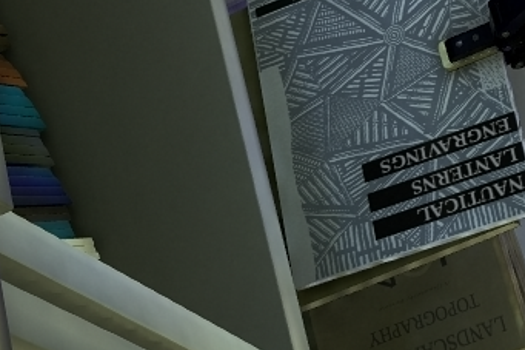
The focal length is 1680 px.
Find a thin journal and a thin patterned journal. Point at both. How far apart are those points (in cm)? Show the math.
Thin journal: at (316, 295), depth ≈ 112.6 cm
Thin patterned journal: at (353, 187), depth ≈ 112.9 cm
Difference across the image ≈ 7.7 cm
Depth difference = 112.9 - 112.6 = 0.3 cm
Distance = √(difference across the image² + depth difference²) = √(7.7² + 0.3²) = 7.7 cm
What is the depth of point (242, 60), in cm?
122.0
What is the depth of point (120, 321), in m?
0.59
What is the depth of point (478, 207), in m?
1.08
